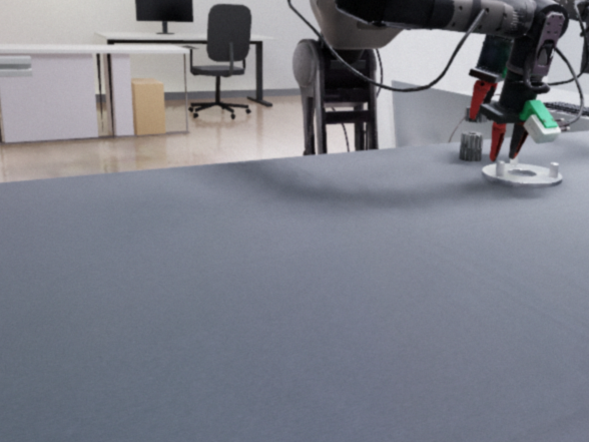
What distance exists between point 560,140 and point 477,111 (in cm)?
36.1

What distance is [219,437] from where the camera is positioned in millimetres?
447

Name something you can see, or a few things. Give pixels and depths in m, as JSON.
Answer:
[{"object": "silver carrier plate", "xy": [537, 179], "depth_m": 1.041}]

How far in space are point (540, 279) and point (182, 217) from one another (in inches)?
18.03

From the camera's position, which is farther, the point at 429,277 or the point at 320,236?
the point at 320,236

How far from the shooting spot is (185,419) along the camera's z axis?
46.7cm

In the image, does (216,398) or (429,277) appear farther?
(429,277)

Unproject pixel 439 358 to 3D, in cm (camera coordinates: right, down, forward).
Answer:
(12.0, 11.4, 53.4)

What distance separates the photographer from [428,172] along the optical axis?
3.640 feet

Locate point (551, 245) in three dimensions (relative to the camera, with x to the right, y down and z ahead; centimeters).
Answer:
(32.0, 3.1, 77.9)

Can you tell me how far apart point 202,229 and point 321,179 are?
285mm

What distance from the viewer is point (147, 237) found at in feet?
2.644

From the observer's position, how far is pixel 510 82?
966mm

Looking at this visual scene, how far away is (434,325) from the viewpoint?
0.587m

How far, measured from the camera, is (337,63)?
151.7 centimetres

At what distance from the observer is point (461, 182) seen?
41.32 inches

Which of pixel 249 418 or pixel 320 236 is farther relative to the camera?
pixel 320 236

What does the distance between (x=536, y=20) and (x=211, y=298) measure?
2.012 feet
